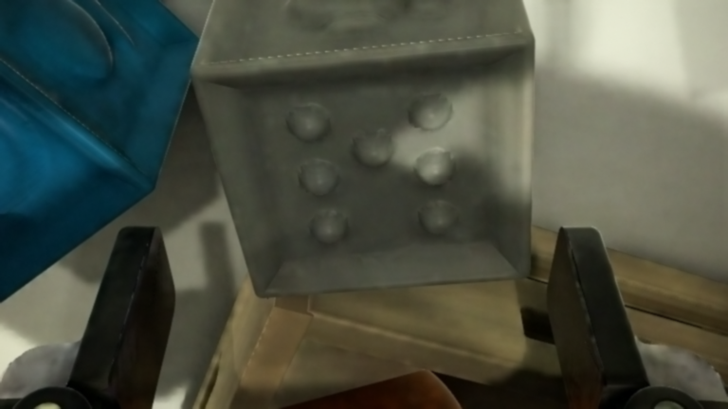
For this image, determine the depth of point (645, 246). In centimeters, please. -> 22.6
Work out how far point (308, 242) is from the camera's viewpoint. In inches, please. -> 6.2
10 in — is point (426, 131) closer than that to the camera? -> yes
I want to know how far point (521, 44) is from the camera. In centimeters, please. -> 12.4
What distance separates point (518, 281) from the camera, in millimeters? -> 199
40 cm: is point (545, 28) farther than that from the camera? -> no
